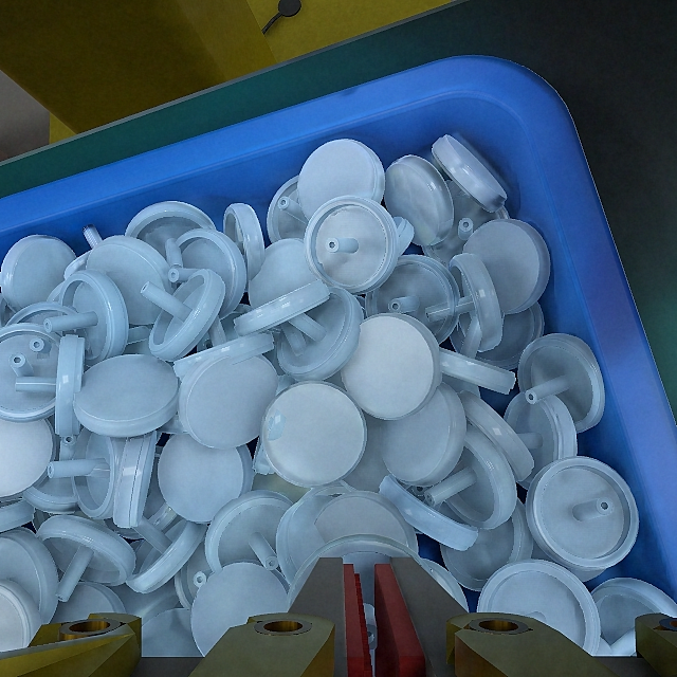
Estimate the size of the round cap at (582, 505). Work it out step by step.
Real size ≈ 3.2 cm
Edge pixels: (582, 456), (582, 570)
Apparent size = 570 - 456 = 114 px
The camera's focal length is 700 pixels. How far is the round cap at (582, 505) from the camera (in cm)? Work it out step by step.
Distance = focal length · real size / apparent size = 700 · 3.2 / 114 = 19.6 cm
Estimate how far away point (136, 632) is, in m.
0.073
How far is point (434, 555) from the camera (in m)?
0.232
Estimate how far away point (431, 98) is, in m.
0.234
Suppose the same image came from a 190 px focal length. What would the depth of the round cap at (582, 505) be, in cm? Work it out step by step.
Distance = focal length · real size / apparent size = 190 · 3.2 / 114 = 5.3 cm
